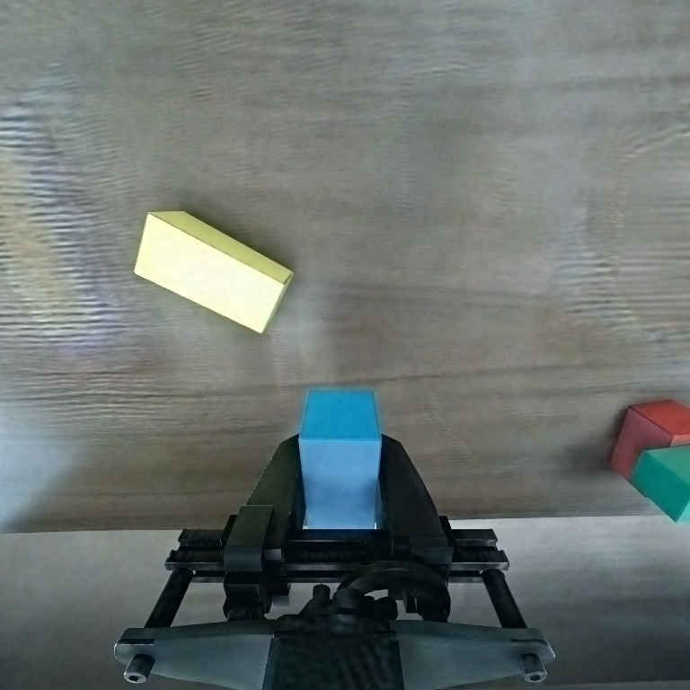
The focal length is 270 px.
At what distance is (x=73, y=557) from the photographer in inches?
9.86

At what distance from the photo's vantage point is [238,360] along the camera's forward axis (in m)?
0.173

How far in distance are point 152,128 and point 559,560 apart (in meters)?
0.421

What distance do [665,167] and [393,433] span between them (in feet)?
0.672

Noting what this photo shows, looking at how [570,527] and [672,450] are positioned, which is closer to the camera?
[672,450]

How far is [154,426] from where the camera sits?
0.196 metres

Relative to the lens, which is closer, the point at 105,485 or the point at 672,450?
the point at 672,450

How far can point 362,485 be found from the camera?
0.102 m

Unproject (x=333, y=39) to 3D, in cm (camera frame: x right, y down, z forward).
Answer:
(-0.5, -12.3, 10.9)

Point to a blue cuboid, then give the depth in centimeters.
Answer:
(347,443), 9.2 centimeters

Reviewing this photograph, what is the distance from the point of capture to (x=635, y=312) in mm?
163

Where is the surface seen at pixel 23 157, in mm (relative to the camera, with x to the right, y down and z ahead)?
(-147, -86, 125)

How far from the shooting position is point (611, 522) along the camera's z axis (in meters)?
0.266

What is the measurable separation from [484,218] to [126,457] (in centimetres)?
29.2

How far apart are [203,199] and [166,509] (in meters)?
0.254

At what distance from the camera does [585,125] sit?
0.123 meters

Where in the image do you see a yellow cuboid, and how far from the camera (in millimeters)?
(228, 268), 120 millimeters

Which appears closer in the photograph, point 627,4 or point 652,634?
point 627,4

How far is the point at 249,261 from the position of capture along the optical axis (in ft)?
0.406
